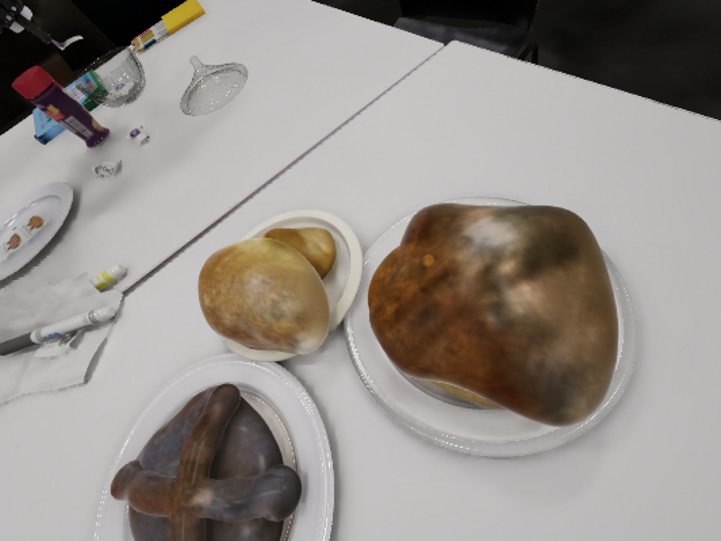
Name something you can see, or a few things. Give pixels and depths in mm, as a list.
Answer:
- white plate (53,204): 490 mm
- clear glass container (217,81): 482 mm
- large brown bread (457,292): 149 mm
- dark brown bread (219,467): 205 mm
- golden bread roll (267,284): 206 mm

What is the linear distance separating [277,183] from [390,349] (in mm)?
269

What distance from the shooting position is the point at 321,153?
37.0 cm

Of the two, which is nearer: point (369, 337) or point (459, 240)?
point (459, 240)

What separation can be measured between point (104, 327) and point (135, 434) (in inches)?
5.55

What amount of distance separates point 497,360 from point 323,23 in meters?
0.60

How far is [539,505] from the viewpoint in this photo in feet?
0.59

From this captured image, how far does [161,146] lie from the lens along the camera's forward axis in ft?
1.59

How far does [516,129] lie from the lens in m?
0.31

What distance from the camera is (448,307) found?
0.15 metres

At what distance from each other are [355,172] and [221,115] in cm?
28.1

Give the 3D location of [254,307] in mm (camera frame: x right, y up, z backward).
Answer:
(-70, -25, -207)

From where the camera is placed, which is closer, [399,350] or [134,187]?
[399,350]

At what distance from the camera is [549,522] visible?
17.4cm

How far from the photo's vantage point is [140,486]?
7.74 inches

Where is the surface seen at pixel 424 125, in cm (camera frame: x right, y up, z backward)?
(6.8, 15.6, -34.5)

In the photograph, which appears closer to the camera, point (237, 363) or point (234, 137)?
point (237, 363)

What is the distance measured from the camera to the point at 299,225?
313 millimetres
